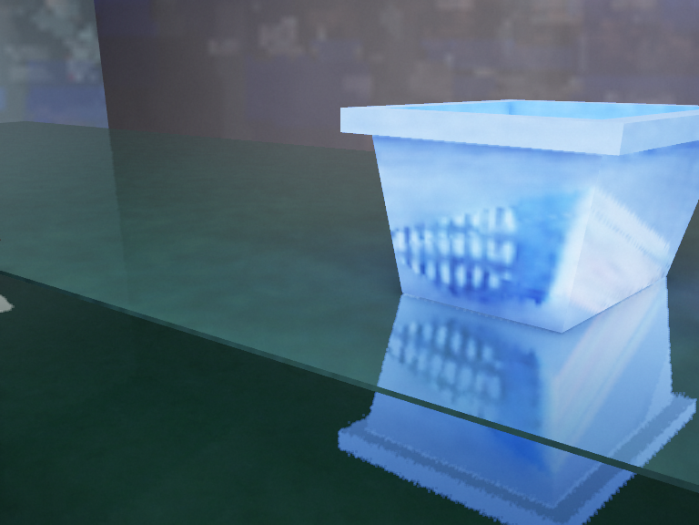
1. depth of pixel (475, 208)
Give it in mm. Reply in plain English.
In camera coordinates, pixel (475, 208) has a depth of 282 millimetres.
2. Identify the one closer to the camera: pixel (171, 475) or the small blue basket near (456, 172). Reply in plain English.
Depth-wise, of pixel (171, 475) and the small blue basket near (456, 172), the nearer is pixel (171, 475).
3. Let me know the depth of pixel (598, 330). Give it in mm. Reply in plain English.
The distance from the camera to pixel (598, 330) is 285 millimetres.
